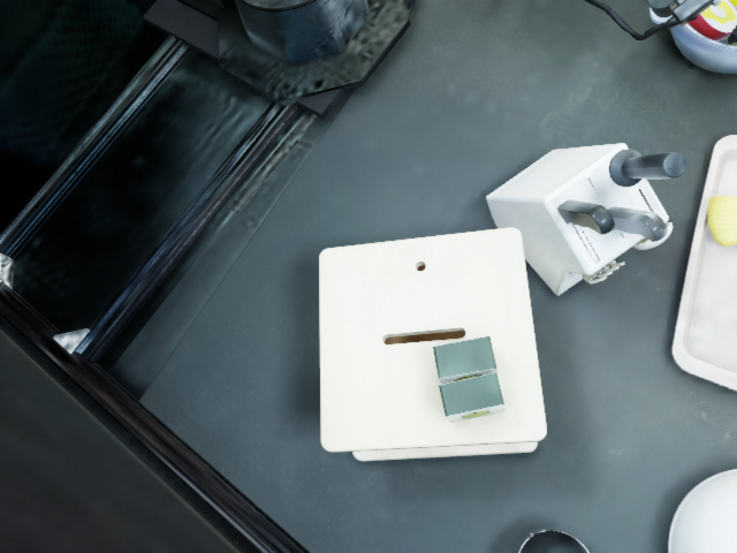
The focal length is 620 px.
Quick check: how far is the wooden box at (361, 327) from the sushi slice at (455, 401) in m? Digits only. 0.098
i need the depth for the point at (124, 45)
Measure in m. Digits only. 0.734
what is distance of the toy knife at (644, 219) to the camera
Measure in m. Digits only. 0.380
